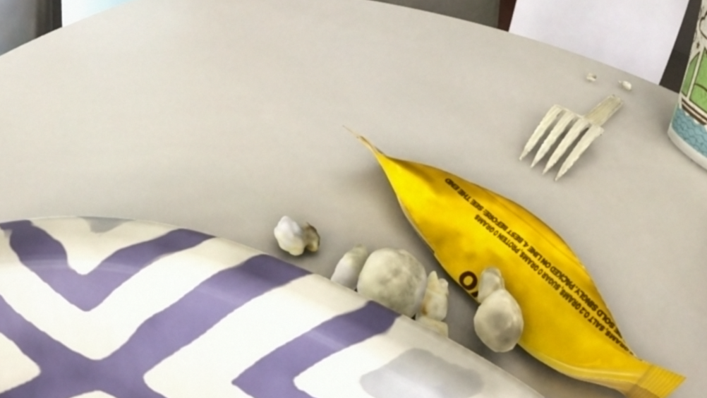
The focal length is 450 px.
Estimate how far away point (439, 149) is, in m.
0.155
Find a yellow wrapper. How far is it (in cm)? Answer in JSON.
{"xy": [456, 233], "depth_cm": 10.6}
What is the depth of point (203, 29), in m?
0.246
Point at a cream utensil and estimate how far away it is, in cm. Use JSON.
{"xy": [597, 116], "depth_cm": 19.9}
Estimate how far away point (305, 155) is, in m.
0.142
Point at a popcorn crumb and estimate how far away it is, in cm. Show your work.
Location: (286, 231)
Opposite edges: (274, 230), (319, 244)
Apparent span = √((319 − 274)² + (244 − 230)²) = 47 px
Physical span ≈ 1.1 cm
Depth = focal length × physical span / apparent span = 450 × 1.1 / 47 = 10.5 cm
